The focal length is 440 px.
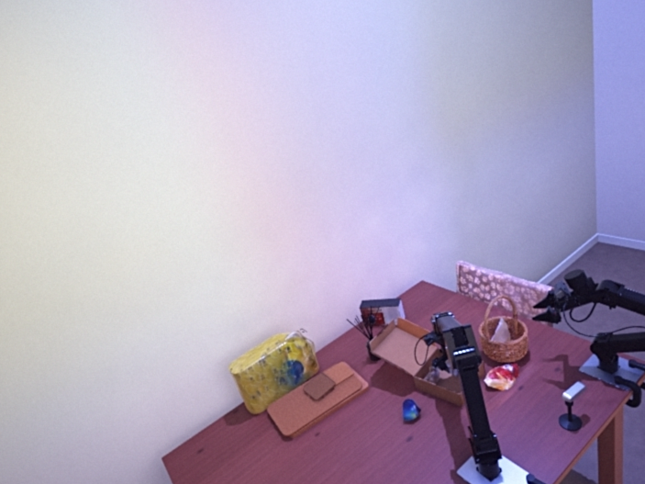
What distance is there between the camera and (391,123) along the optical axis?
2183mm

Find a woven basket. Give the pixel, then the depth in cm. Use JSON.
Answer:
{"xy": [512, 354], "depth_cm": 168.0}

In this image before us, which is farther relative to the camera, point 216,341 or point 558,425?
point 216,341

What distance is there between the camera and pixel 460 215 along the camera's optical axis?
2.61 meters

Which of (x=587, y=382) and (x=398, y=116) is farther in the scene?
(x=398, y=116)

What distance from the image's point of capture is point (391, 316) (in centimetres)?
210.9

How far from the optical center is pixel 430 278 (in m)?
2.58

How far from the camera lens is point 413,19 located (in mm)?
2131

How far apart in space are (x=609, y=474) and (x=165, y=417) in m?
1.79

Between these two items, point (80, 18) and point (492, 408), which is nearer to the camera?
point (80, 18)

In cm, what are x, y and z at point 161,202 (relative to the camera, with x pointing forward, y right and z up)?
(165.3, -59.4, 14.6)

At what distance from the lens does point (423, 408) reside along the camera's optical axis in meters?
1.63

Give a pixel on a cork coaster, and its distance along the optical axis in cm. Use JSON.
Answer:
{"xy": [316, 383], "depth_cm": 184.9}

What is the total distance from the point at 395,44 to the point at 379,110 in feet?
1.03

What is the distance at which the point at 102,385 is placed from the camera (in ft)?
5.46

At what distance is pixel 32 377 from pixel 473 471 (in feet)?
4.88

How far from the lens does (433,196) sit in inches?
96.48

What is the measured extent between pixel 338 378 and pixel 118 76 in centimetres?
139.4

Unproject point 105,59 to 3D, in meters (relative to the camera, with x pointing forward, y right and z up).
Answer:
(1.463, -0.710, 0.596)
